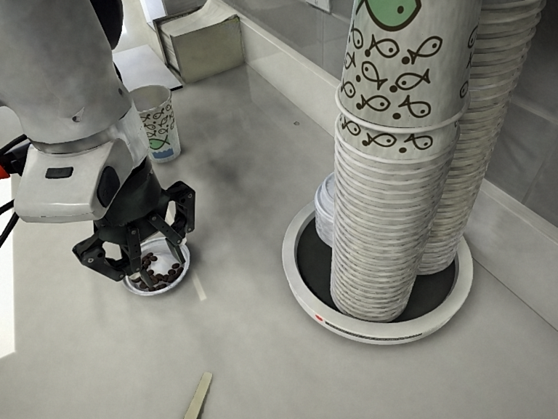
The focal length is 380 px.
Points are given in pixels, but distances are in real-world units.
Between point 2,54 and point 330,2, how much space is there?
0.47 m

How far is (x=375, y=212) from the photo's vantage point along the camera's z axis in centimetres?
29.5

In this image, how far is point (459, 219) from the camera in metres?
0.39

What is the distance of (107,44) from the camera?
283mm

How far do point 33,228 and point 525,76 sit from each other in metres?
0.69

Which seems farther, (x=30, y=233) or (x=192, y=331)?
(x=30, y=233)

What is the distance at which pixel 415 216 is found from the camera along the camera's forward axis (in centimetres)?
29.2

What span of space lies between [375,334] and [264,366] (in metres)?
0.13

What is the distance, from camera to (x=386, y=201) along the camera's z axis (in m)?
0.28

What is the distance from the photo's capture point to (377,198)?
0.28m

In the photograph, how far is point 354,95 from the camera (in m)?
0.24

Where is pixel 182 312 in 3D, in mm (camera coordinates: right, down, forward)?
(-121, 129, 474)

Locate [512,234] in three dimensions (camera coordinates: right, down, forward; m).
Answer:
(0.260, 0.028, 0.420)

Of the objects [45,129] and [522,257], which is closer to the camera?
[45,129]

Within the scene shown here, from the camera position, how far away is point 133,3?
4.481ft

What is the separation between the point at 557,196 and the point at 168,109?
548mm

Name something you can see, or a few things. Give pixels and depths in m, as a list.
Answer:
- pale yellow spoon (204, 384): 0.408 m
- napkin holder (209, 46): 0.871 m

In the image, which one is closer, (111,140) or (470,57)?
(470,57)
